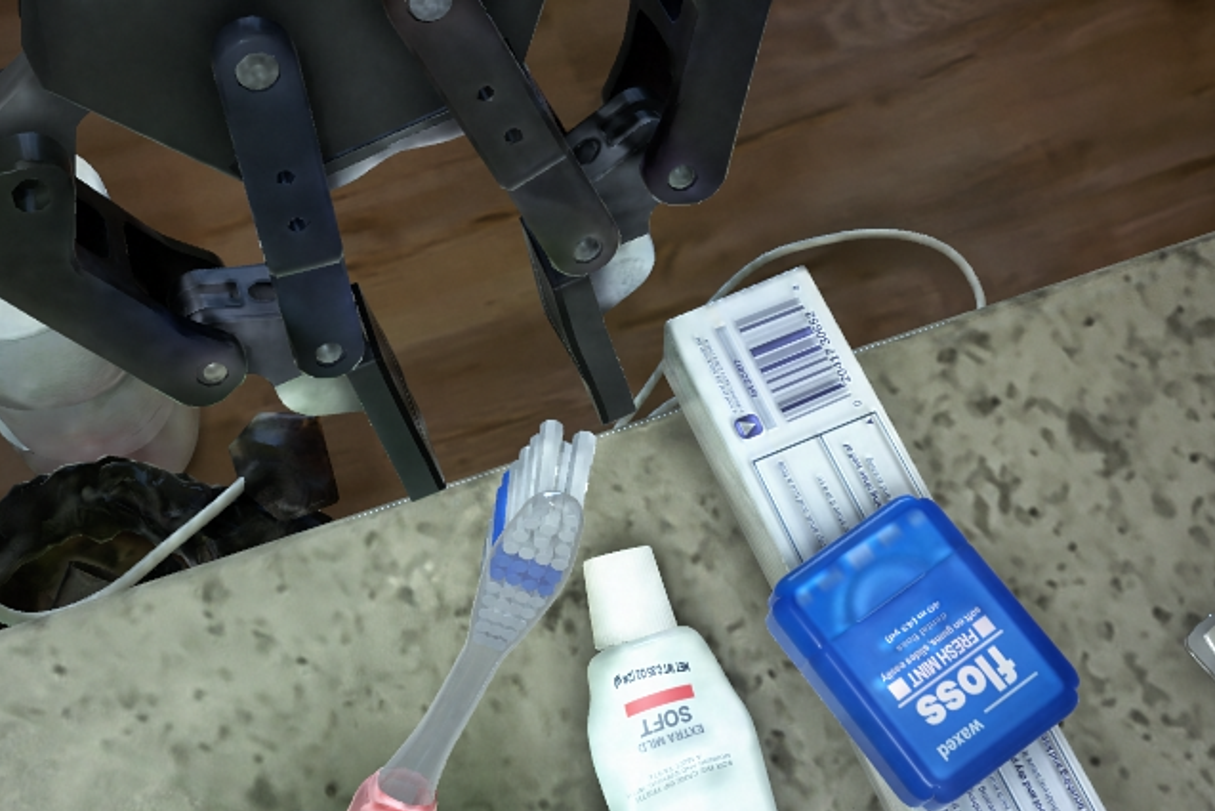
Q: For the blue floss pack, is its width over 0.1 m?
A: No
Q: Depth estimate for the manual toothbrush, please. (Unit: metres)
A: Relative to the camera, the manual toothbrush sits at a depth of 0.213 m.
